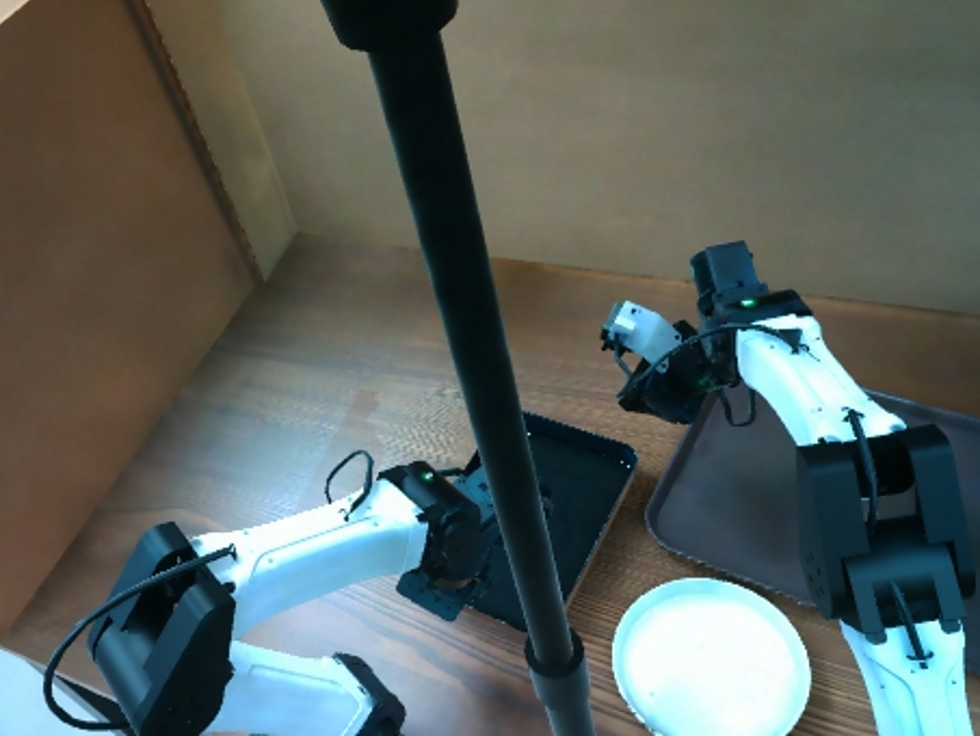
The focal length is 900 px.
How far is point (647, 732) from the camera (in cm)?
89.3
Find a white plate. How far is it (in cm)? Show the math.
Pixel: (686, 635)
Edges: (612, 656), (806, 656)
Apparent span = 806 − 612 = 194 px
Physical span ≈ 18.4 cm
Depth = focal length × physical span / apparent span = 900 × 18.4 / 194 = 85.4 cm
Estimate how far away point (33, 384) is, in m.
1.148
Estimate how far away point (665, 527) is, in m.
1.033
